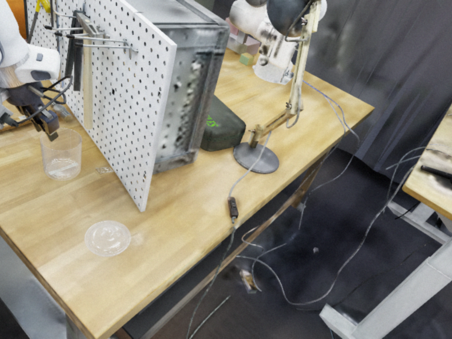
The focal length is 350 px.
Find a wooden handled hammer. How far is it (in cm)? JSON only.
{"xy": [86, 70], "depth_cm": 79.1}
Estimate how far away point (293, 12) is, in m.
0.91
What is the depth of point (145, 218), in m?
0.81
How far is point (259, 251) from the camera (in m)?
1.79
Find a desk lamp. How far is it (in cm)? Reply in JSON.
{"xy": [301, 15], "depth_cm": 89.9}
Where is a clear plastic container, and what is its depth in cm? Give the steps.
Location: (65, 148)
Endpoints: (60, 127), (60, 180)
Size in pixels = 180 - 127 = 53 px
Actual size: about 12.6 cm
Depth = focal length * actual size / size in pixels = 350 * 12.6 / 53 = 83.2 cm
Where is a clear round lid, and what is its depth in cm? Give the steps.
Location: (96, 241)
Endpoints: (84, 238), (131, 238)
Size in pixels = 131 - 84 = 47 px
Actual size: about 9.4 cm
Depth = focal length * actual size / size in pixels = 350 * 9.4 / 47 = 70.0 cm
